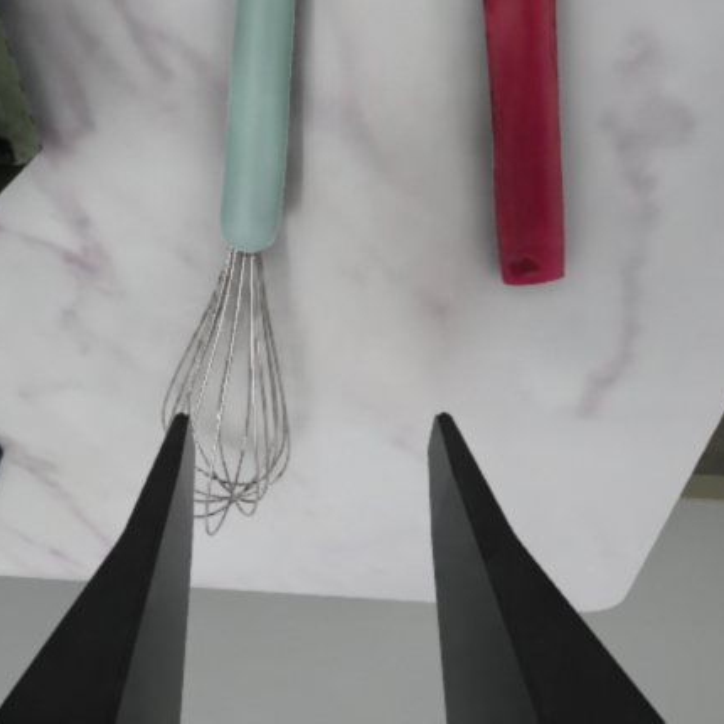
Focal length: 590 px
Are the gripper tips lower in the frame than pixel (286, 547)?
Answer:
No
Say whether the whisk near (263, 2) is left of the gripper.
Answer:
Yes
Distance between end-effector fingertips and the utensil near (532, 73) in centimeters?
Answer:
~12.6 cm
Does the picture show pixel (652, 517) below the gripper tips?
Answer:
Yes
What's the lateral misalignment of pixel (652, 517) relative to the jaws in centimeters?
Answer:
Right 20.2 cm
